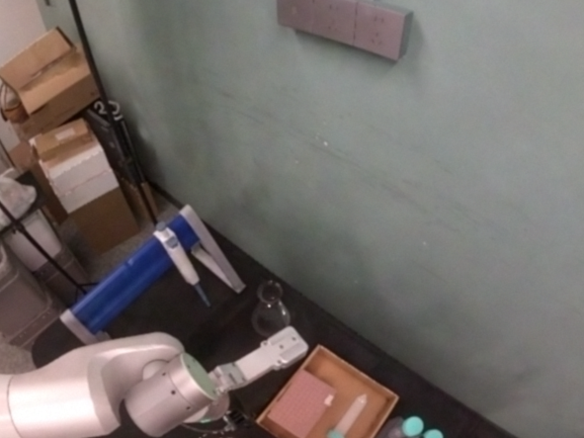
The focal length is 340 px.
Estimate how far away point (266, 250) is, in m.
1.467
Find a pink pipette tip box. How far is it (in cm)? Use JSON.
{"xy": [295, 418], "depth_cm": 55.1}
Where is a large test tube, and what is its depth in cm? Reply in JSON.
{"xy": [358, 403], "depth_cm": 58.5}
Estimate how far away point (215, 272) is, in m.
0.807
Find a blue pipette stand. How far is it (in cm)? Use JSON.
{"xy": [144, 263], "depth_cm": 55.6}
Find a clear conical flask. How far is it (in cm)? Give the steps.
Location: (276, 318)
Edges: (254, 308), (287, 308)
Size in the image = 287 - 254 = 33 px
Actual size ≈ 6.8 cm
Depth = focal length * actual size / size in the image = 340 * 6.8 / 33 = 70.1 cm
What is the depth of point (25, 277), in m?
1.076
